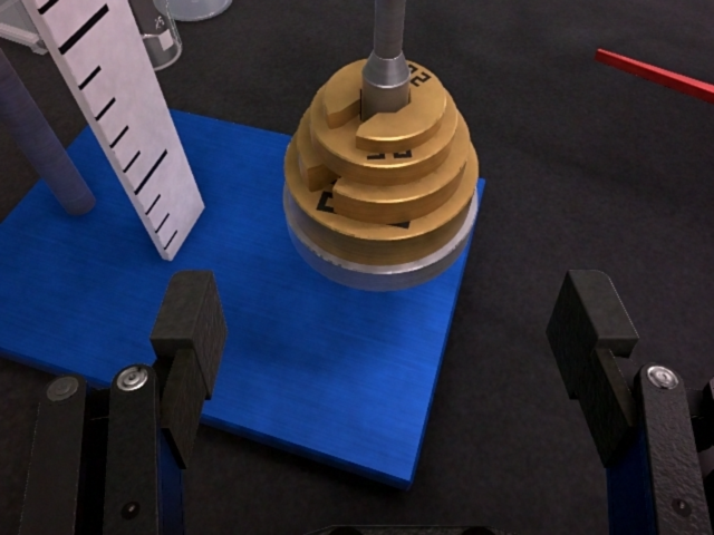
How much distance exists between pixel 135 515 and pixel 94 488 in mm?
24

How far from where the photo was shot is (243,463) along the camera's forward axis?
0.169 metres

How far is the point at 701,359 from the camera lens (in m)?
0.189

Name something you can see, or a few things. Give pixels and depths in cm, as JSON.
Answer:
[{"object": "pointer", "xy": [688, 86], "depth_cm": 13.0}, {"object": "mass", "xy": [336, 240], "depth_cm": 13.1}, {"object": "grey disc", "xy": [397, 281], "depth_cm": 13.9}, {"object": "stem", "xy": [382, 62], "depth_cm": 11.2}]

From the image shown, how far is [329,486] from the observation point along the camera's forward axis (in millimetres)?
165

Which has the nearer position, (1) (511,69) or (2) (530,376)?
(2) (530,376)

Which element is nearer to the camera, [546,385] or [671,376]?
[671,376]

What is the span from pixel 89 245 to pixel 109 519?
15.7 centimetres

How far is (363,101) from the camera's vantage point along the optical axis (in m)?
0.122

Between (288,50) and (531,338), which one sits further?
(288,50)

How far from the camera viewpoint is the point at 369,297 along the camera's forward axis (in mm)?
188

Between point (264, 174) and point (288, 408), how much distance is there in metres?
0.103

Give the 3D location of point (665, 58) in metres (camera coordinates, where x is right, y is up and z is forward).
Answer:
(0.170, 0.115, 0.288)

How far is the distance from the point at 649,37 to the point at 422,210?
259mm

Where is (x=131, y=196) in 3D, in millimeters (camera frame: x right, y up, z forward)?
(-72, 23, 167)

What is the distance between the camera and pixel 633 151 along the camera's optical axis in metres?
0.248

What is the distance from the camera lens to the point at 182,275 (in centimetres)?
10.1

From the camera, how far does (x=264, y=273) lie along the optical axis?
0.635ft
